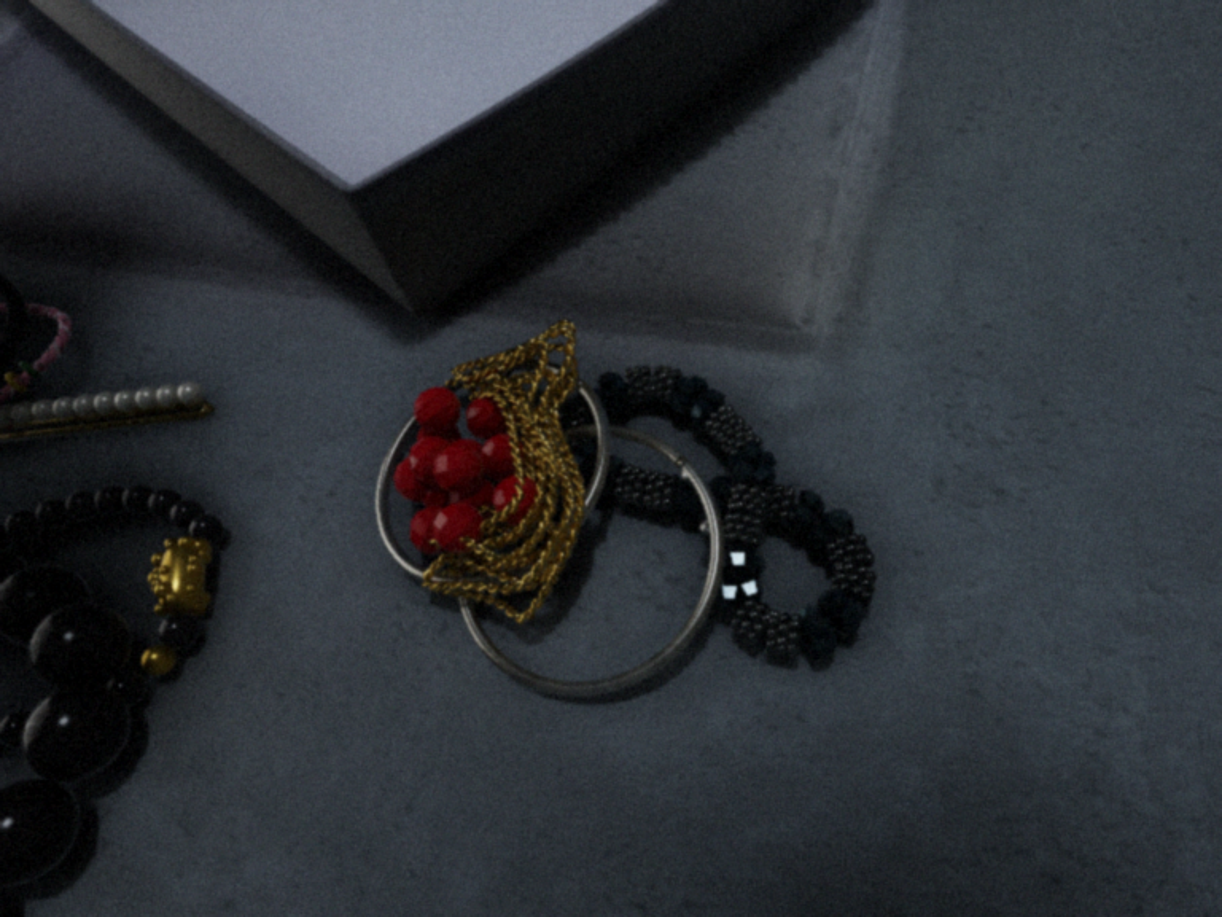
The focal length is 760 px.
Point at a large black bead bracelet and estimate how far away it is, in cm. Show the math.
Position in the image: (85, 742)
Edges: (66, 568), (66, 854)
Size in pixels = 854 - 568 = 286 px
Real size ≈ 5.0 cm
Depth = focal length · real size / size in pixels = 760 · 5.0 / 286 = 13.3 cm
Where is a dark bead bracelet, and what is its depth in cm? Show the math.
Position in the image: (754, 500)
Edges: (672, 367), (836, 646)
Size in pixels = √((836 - 672)² + (646 - 367)²) = 324 px
Real size ≈ 6.3 cm
Depth = focal length · real size / size in pixels = 760 · 6.3 / 324 = 14.8 cm
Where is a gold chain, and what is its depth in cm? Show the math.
Position in the image: (465, 499)
Edges: (394, 479), (578, 470)
Size in pixels = √((578 - 394)² + (479 - 470)²) = 184 px
Real size ≈ 3.6 cm
Depth = focal length · real size / size in pixels = 760 · 3.6 / 184 = 14.9 cm
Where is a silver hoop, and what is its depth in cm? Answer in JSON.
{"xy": [614, 682], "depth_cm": 12.7}
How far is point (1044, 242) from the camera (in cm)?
17.1
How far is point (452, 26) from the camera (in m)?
0.239
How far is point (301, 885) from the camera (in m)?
0.122
